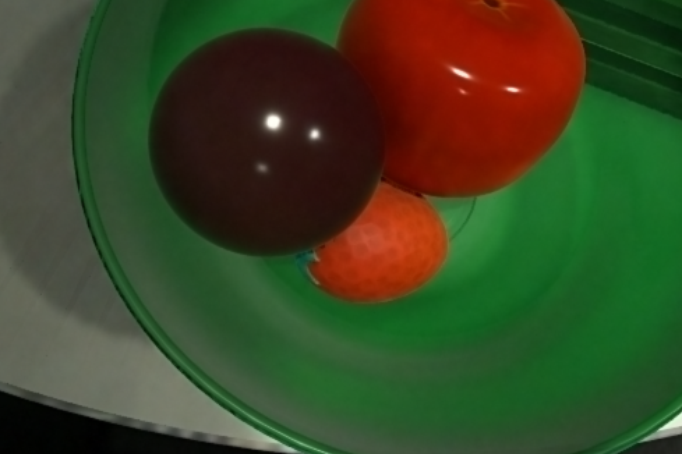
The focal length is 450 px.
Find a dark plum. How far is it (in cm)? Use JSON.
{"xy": [286, 185], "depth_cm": 8.7}
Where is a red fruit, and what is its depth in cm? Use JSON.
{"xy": [509, 74], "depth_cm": 10.6}
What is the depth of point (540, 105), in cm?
11.0
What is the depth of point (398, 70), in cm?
10.8
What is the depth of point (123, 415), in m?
0.141
